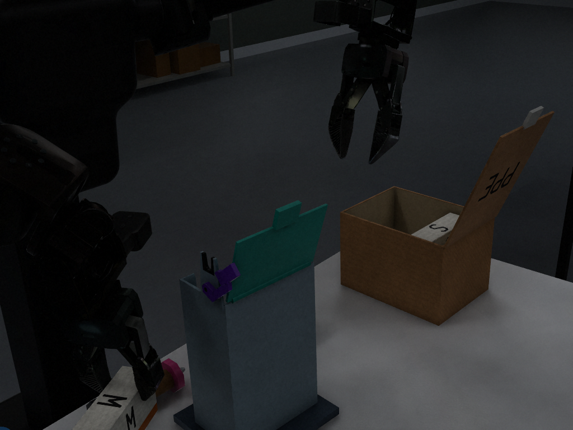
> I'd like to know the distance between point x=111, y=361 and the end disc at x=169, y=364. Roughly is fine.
151 centimetres
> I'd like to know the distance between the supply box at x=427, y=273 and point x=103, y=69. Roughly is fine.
64 centimetres
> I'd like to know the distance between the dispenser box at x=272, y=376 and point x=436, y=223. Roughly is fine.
48 centimetres
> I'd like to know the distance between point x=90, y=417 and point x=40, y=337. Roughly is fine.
70 centimetres
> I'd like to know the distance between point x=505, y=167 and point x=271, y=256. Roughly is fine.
47 centimetres
